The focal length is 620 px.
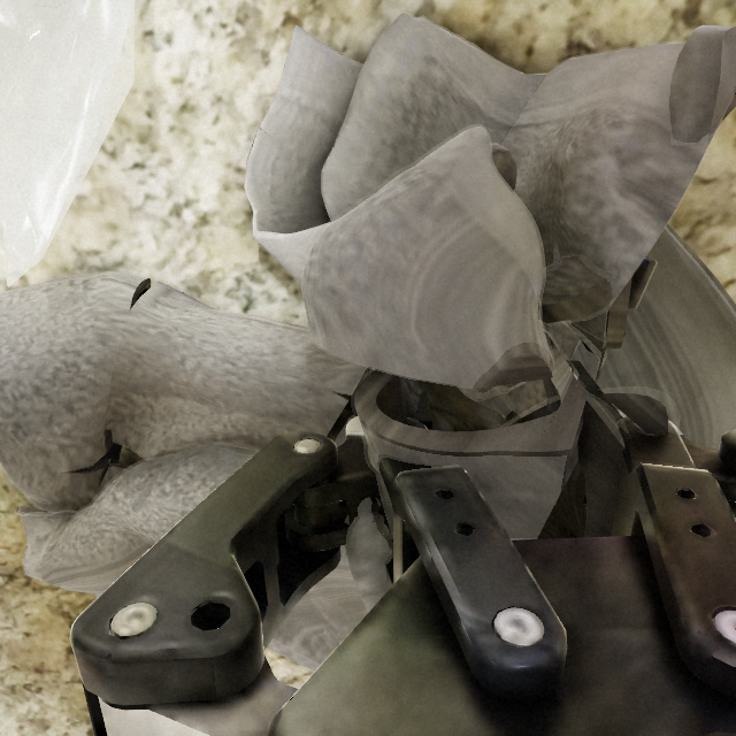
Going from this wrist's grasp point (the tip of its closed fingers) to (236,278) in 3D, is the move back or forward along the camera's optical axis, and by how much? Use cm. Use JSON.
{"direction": "forward", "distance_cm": 3.8}

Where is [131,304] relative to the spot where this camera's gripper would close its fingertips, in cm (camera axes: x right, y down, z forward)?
(-10.5, -2.6, 2.1)

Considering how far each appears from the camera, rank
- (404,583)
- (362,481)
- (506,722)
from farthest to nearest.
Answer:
1. (362,481)
2. (404,583)
3. (506,722)

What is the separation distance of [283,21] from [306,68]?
0.048 ft

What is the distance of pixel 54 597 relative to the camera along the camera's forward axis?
269 millimetres

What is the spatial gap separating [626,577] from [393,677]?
37mm

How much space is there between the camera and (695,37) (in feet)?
0.332

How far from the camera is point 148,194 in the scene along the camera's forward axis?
199 millimetres

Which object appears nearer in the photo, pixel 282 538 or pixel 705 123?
pixel 705 123

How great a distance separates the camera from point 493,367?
104 mm

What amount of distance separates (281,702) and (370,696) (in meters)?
0.014

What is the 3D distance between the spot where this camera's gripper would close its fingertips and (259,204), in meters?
0.086

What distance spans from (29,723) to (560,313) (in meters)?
0.329

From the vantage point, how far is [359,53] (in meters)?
0.181

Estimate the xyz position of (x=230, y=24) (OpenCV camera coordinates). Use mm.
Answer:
(-40, -99, 179)

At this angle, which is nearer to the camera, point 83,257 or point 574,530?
point 574,530

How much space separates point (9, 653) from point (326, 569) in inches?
9.49

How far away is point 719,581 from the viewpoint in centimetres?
7.8

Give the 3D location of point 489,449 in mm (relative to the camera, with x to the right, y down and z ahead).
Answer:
(21, 14, 110)

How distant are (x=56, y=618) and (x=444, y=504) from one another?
25.1 centimetres

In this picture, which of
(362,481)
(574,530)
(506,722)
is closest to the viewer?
(506,722)

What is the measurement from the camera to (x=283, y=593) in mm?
114

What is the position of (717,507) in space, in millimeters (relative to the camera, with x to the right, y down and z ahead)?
(52, 21, 92)

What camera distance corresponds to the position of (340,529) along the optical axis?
0.122 meters

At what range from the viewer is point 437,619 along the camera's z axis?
8.1cm

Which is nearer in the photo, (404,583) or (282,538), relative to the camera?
(404,583)

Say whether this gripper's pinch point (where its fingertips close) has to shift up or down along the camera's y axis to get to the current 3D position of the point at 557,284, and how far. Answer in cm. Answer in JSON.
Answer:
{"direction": "up", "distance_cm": 2.3}
